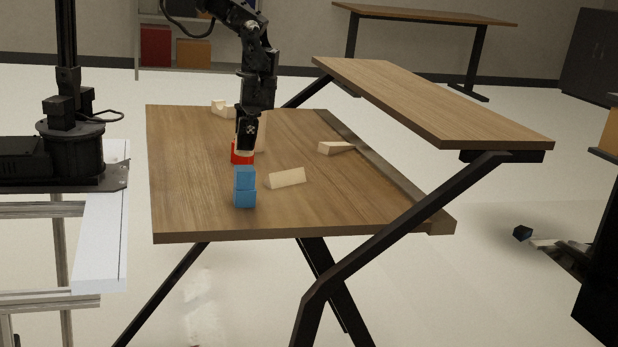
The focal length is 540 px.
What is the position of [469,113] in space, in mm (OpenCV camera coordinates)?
(279, -104, 946)

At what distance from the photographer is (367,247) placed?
0.79 m

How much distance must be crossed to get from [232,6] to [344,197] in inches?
13.72

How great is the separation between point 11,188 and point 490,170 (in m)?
0.71

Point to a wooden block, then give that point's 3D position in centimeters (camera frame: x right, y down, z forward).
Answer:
[334,146], at (5.1, -5.3, 107.0)

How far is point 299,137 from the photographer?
1.15m

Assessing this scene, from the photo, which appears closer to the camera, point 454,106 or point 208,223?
point 208,223

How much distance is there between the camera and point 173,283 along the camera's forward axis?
1.47m

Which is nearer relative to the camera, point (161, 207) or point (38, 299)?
point (38, 299)

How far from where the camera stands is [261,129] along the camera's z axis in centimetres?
102.0

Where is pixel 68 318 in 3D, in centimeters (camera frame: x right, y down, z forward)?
(-52.6, 31.7, 115.4)

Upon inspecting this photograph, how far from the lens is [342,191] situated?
90.4 cm

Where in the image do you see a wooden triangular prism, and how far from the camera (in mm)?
(283, 180), 894 mm

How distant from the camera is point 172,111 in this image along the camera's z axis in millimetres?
1227

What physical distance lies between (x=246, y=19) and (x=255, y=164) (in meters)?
0.32

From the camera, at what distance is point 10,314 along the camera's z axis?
600 mm

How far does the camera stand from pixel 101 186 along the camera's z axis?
83.2 centimetres

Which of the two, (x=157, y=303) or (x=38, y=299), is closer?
(x=38, y=299)

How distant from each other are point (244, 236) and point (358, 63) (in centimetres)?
69.4
